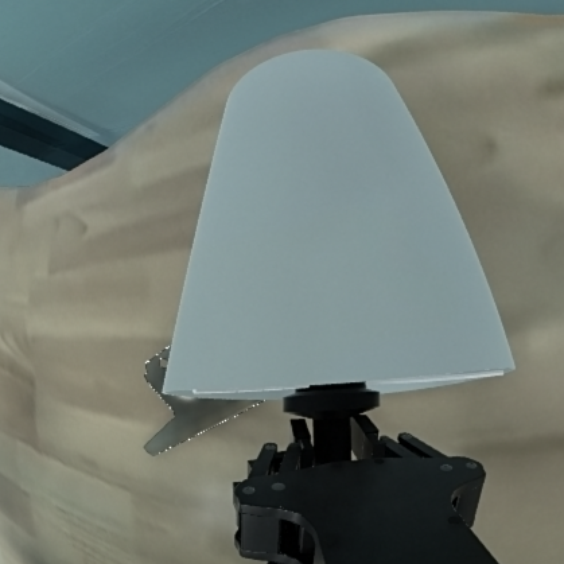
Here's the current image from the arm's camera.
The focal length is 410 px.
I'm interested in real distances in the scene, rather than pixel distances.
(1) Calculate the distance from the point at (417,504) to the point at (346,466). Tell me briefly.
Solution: 33 millimeters
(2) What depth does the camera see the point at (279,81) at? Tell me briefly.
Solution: About 180 millimeters.
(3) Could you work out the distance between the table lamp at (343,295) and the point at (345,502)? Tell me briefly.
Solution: ~65 millimeters
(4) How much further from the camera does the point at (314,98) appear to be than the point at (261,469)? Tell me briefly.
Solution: Close to 23 millimeters.
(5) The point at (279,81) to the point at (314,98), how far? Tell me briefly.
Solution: It's about 26 millimeters.
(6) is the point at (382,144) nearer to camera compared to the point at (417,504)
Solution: no
